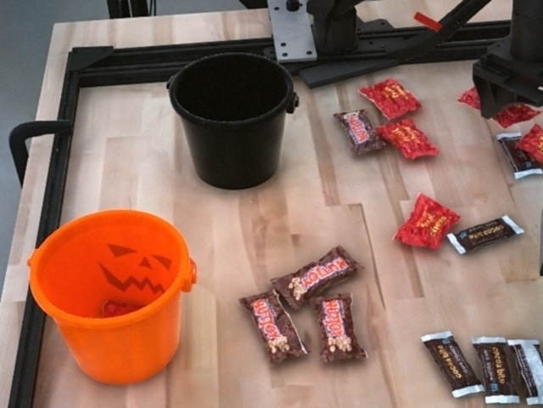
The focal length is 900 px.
From the camera's viewpoint, is pixel [0, 287] closer in than the black bucket seen at [232, 152]?
No.

Which of pixel [333, 59] or pixel [462, 236] is the shorter distance from the camera? Use a full sentence.
Of pixel [333, 59] and pixel [462, 236], the lower depth value goes to pixel [462, 236].

Need depth of the orange pumpkin bucket seen at [109, 256] from the camera. Answer in cm. Use a full sentence.
The orange pumpkin bucket seen at [109, 256] lies at roughly 93.9 centimetres from the camera.

Could you check if the brown candy bar seen at [272, 325] is closer to the camera than 200 centimetres?
Yes.

What's the range from the camera to pixel [368, 107], in cm? Tell me briefly.
Pixel [368, 107] appears at a camera distance of 122.9 centimetres.

Please estimate how far the orange pumpkin bucket seen at [109, 256] lies from the black bucket seen at [232, 152]. Answer in cm. Use a full sentence.
The real-world distance between the orange pumpkin bucket seen at [109, 256] and the black bucket seen at [232, 152] is approximately 20.6 centimetres.

Roughly how far is pixel [477, 156] from the brown candy bar seen at [272, 325] in the actual scene, in cm? Use a full sentence.
Measured in 3D, the distance from pixel [477, 156] to the brown candy bar seen at [272, 325] is 38.5 centimetres.

Depth of pixel [385, 268] from the viewer, in cm? Tell me briefly.
The distance from the camera to pixel [385, 268] is 100.8 centimetres.

